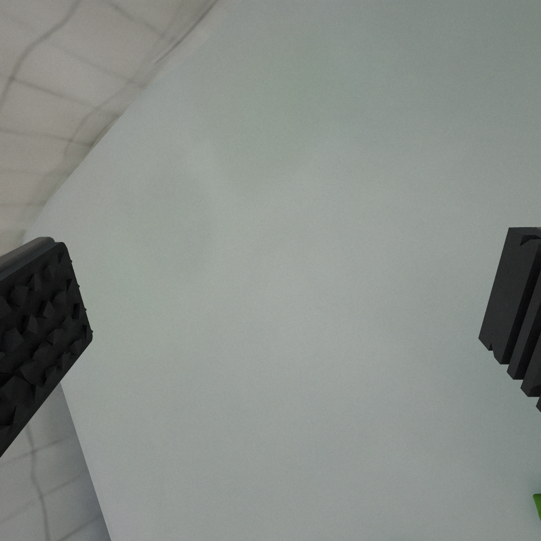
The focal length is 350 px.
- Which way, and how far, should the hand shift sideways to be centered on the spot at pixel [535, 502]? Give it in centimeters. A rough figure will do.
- Right by 12 cm
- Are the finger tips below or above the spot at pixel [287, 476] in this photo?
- Above
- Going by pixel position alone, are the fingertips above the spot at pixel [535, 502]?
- Yes
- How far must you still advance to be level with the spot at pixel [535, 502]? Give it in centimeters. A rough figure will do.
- 4 cm
